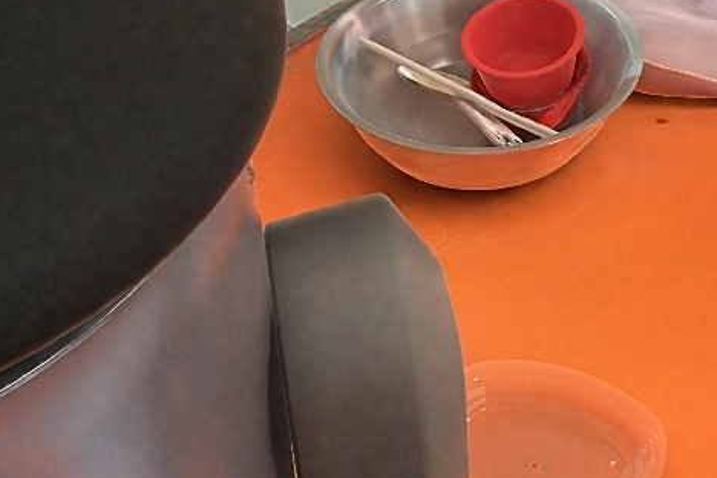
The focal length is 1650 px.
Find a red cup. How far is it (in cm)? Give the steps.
Pixel: (532, 26)
Edge pixels: (461, 49), (579, 49)
Size in pixels = 579 - 461 = 118 px
Physical size ≈ 8.7 cm
Distance from the camera = focal length * physical size / size in pixels = 1650 * 8.7 / 118 = 121.7 cm
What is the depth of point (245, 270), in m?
0.56
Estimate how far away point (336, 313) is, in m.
0.61
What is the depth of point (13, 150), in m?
0.44
